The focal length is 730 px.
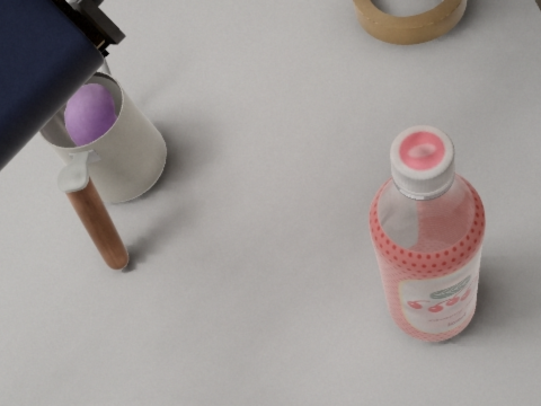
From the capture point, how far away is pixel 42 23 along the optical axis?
0.340m

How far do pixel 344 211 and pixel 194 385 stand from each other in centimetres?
17.5

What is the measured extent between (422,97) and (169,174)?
0.224m

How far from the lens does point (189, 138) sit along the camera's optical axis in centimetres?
63.9

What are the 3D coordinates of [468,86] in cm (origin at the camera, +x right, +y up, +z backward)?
(16.5, 9.7, -60.2)

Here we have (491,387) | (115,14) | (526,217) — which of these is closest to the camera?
(491,387)

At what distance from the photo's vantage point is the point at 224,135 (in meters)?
0.632

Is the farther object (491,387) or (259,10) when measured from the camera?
(259,10)

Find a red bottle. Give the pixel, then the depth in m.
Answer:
[422,228], 0.370 m

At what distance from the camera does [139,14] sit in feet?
2.358

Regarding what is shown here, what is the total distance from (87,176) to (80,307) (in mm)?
119

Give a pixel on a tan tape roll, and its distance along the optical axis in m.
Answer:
(390,32), 0.622 m

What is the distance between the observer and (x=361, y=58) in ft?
2.095

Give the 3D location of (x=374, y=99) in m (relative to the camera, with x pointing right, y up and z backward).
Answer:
(0.089, 0.088, -0.616)

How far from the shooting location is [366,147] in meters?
0.597

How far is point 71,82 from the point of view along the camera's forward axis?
355 mm

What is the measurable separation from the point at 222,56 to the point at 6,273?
268 millimetres

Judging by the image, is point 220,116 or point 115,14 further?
point 115,14

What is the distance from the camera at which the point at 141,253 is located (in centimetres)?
59.8
